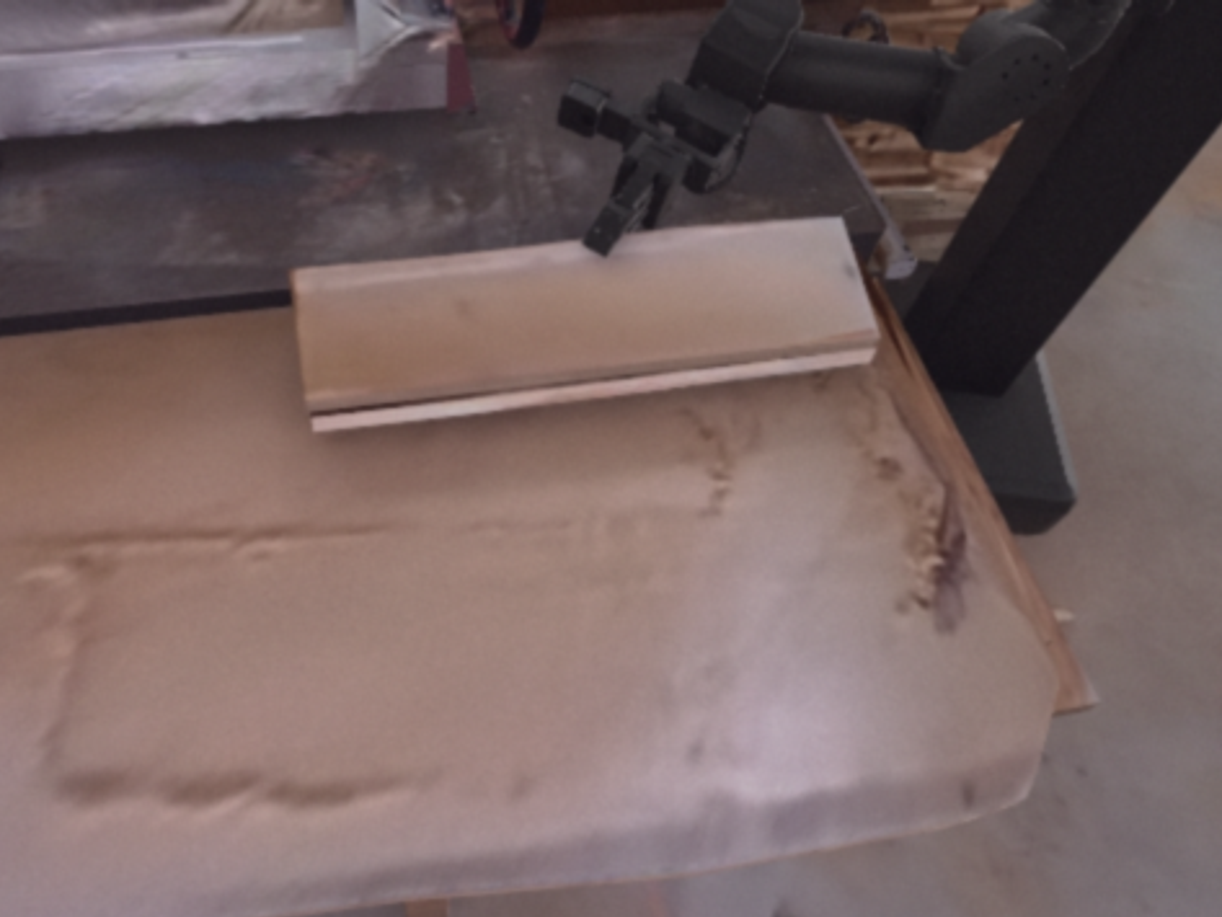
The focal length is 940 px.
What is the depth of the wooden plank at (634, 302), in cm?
87.9
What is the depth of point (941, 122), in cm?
94.0
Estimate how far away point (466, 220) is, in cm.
103.0
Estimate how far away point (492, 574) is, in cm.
78.9
